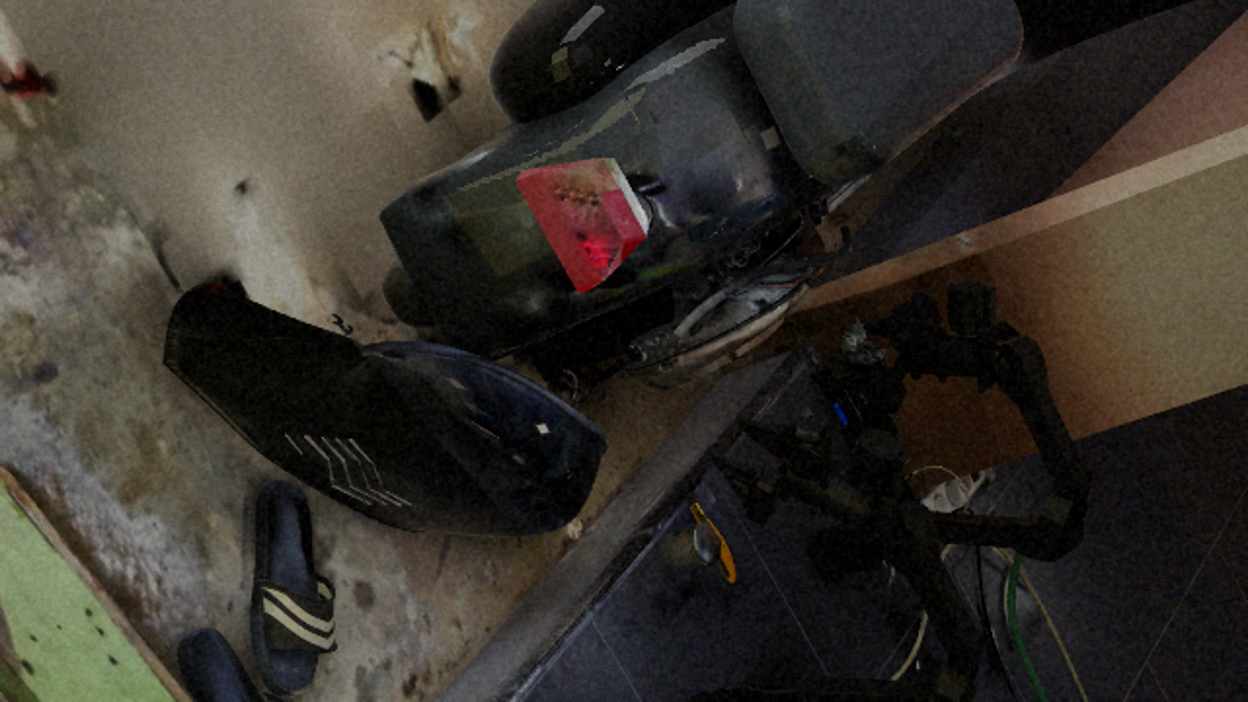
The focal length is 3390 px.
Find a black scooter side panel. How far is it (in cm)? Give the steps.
Location: (523, 453)
Edge pixels: (164, 364), (592, 485)
Span in pixels = √((592 − 164)² + (485 − 364)²) = 445 px
True span ≈ 55.8 cm
Depth = focal length × true span ÷ span in pixels = 3390 × 55.8 ÷ 445 = 425.1 cm
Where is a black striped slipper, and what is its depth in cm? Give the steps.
Location: (285, 638)
Edge pixels: (288, 481), (295, 696)
Span in pixels = √((295 − 288)² + (696 − 481)²) = 215 px
True span ≈ 28.1 cm
Depth = focal length × true span ÷ span in pixels = 3390 × 28.1 ÷ 215 = 443.1 cm
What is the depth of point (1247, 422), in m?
6.123
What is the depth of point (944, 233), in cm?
545.9
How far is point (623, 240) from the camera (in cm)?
413.4
